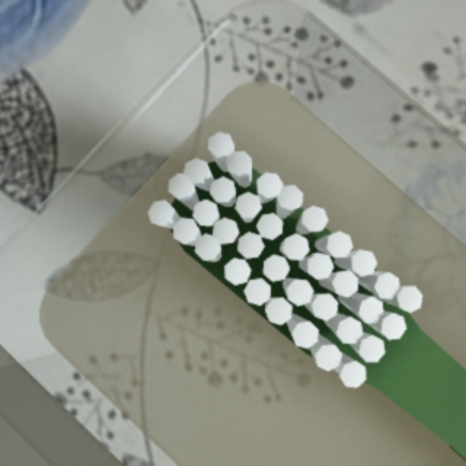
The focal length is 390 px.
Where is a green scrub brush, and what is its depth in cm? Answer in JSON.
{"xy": [321, 316], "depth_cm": 9.2}
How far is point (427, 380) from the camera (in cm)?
10.6
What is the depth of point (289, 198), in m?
0.094
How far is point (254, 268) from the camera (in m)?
0.108
